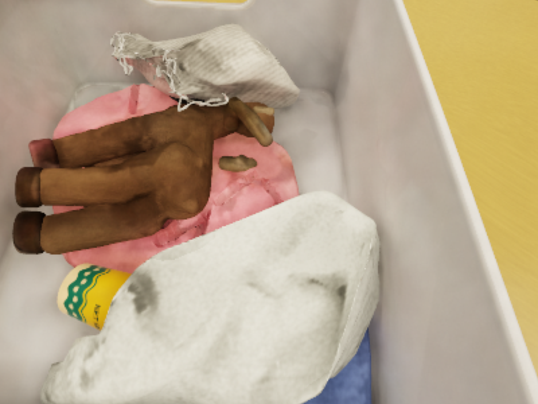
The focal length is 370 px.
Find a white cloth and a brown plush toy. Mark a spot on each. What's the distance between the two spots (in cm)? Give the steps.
White cloth: pixel (246, 294), depth ~ 23.5 cm
Brown plush toy: pixel (154, 162), depth ~ 25.5 cm
Gap in the image plane ~ 10.8 cm
Depth gap = 25.5 - 23.5 = 2.0 cm
Distance = sqrt(gap in the image plane**2 + depth gap**2) = sqrt(10.8**2 + 2.0**2) = 11.0 cm
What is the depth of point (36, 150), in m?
0.250
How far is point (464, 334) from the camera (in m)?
0.141
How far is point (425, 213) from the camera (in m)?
0.176
